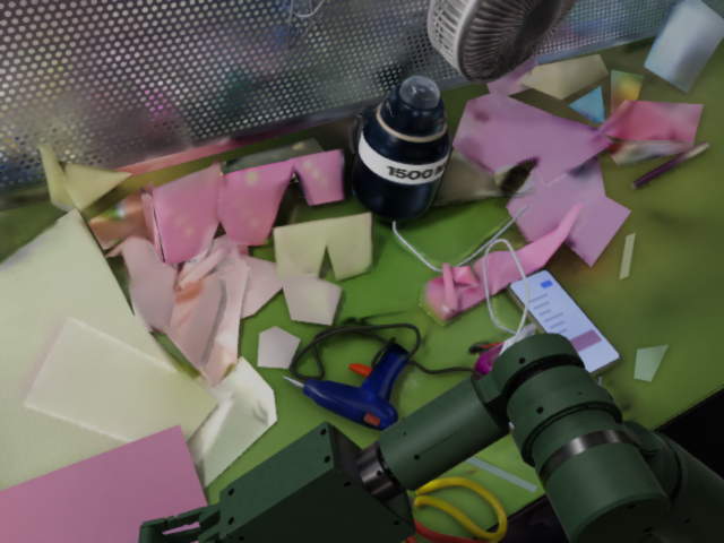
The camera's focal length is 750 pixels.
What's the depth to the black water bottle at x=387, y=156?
94.8 centimeters

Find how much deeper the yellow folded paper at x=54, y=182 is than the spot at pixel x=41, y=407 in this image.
13.5 centimeters

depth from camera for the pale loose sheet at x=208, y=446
77.8 centimeters

